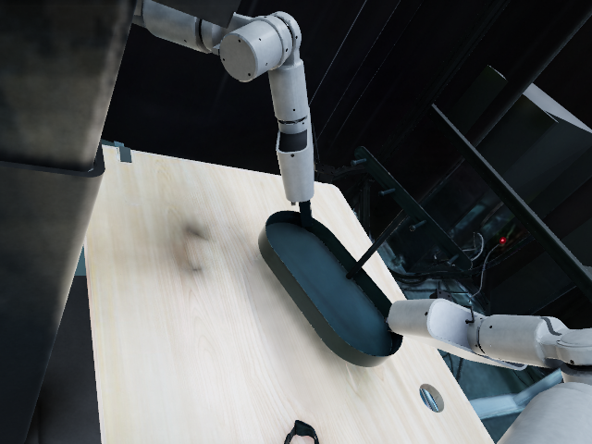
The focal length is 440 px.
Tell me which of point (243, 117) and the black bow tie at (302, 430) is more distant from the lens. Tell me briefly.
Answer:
My answer is point (243, 117).
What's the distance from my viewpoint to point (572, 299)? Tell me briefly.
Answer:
It's about 216 cm away.
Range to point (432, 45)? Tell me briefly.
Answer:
192 cm, roughly.
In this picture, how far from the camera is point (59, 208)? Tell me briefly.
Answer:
Looks like 39 cm.
